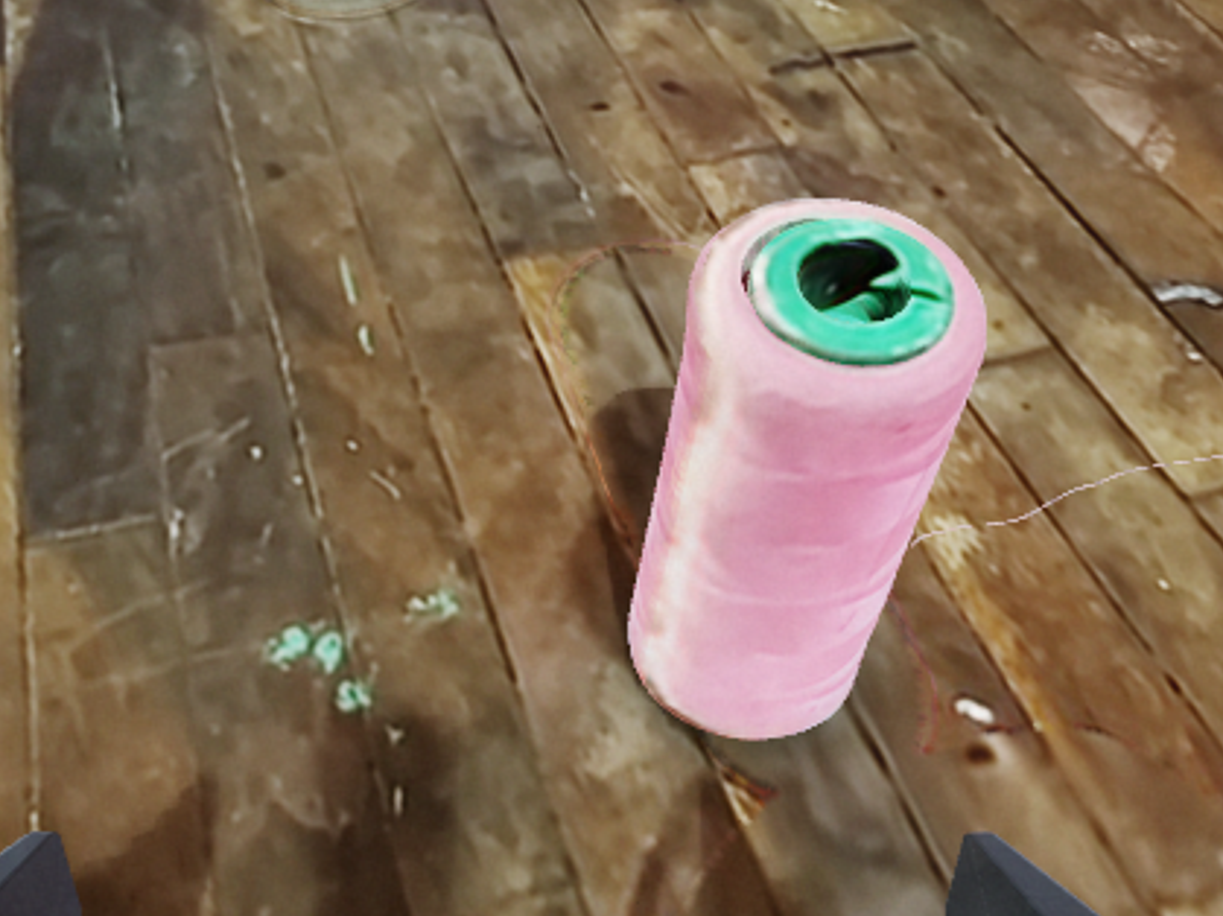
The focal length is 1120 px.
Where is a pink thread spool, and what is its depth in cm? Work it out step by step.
Pixel: (833, 497)
Edge pixels: (665, 446), (927, 493)
Size in the image = √((927 − 665)² + (493 − 446)²) = 266 px
Real size ≈ 4.4 cm
Distance = focal length × real size / size in the image = 1120 × 4.4 / 266 = 18.5 cm
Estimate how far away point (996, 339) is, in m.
0.318
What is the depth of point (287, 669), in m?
0.259
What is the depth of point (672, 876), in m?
0.229
